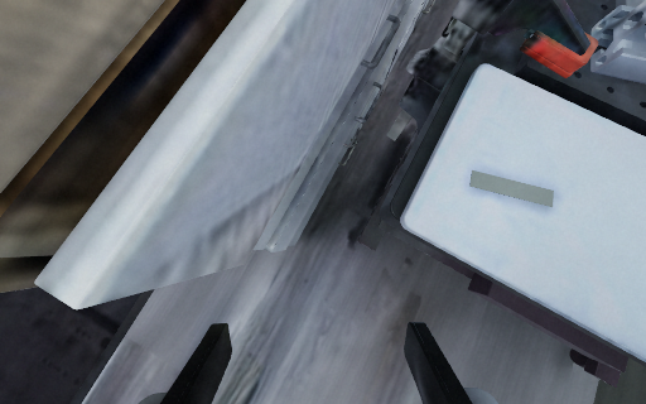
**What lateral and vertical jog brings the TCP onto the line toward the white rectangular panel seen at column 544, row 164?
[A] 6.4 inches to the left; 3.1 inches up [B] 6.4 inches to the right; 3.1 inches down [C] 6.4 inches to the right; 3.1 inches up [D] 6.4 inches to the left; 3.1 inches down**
[C]

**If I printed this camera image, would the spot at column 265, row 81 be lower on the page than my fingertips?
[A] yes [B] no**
[B]

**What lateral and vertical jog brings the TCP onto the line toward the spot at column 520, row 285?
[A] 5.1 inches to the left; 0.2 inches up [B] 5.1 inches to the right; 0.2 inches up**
[B]

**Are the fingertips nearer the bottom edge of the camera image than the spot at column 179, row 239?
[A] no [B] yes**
[B]

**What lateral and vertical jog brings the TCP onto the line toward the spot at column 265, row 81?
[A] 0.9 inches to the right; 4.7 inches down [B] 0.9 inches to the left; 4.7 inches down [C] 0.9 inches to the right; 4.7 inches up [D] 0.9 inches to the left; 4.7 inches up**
[D]

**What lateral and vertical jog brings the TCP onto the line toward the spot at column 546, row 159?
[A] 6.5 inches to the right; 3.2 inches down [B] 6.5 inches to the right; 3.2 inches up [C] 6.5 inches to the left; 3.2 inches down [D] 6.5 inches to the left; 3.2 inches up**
[B]

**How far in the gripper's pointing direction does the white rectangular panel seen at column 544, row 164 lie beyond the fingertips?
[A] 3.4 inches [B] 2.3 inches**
[B]

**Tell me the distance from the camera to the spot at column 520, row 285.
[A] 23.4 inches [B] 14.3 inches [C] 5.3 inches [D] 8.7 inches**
[C]

